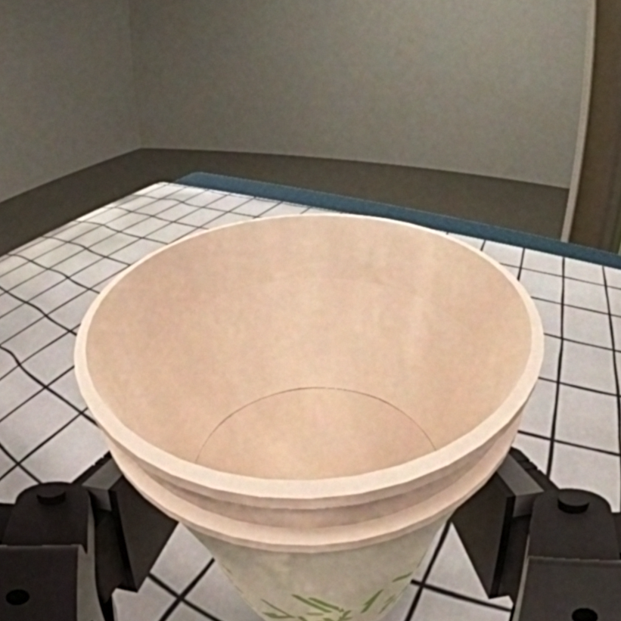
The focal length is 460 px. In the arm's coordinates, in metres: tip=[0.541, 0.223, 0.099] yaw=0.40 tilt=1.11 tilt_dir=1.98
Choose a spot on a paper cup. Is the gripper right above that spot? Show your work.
Paper cup: at (324, 430)
Going straight down, the gripper lands at: (320, 543)
Error right in the picture: about 0.002 m
Error up in the picture: about 0.024 m
Picture right, in the arm's axes = (cos(yaw), sin(yaw)) = (cos(0.40), sin(0.40)) = (0.921, 0.389)
Picture up, in the arm's axes = (-sin(yaw), cos(yaw)) = (-0.389, 0.921)
Move = error right * picture right + error up * picture up = 0.002 * (0.921, 0.389) + 0.024 * (-0.389, 0.921) = (-0.007, 0.023) m
Target = tip + move = (0.541, 0.223) + (-0.007, 0.023) = (0.534, 0.246) m
Distance to move = sqrt((-0.007)^2 + 0.023^2) = 0.024 m
Lined up (within 0.02 m)? 0.024 >= 0.02, so no
